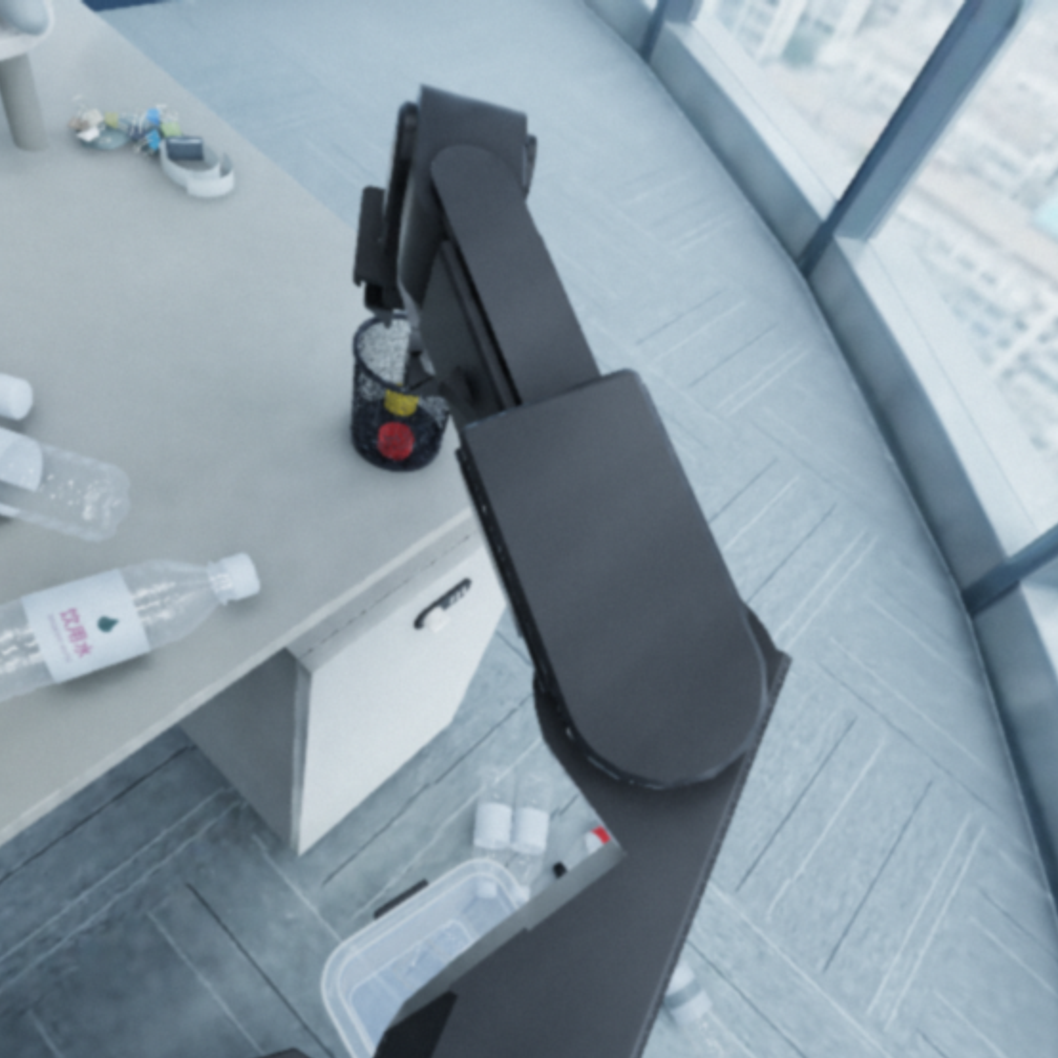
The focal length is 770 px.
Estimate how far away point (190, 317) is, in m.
0.71
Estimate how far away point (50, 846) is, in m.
1.12
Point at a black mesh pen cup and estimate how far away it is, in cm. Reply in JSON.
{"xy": [371, 451], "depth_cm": 65.8}
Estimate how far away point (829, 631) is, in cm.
170.7
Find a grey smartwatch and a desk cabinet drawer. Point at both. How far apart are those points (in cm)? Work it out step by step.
Grey smartwatch: at (176, 148), depth ≈ 80.9 cm
Desk cabinet drawer: at (340, 707), depth ≈ 77.2 cm
Offset across the image ≈ 61.2 cm
Depth offset = 80.9 - 77.2 = 3.7 cm
Total distance = √(offset across the image² + depth offset²) = √(61.2² + 3.7²) = 61.3 cm
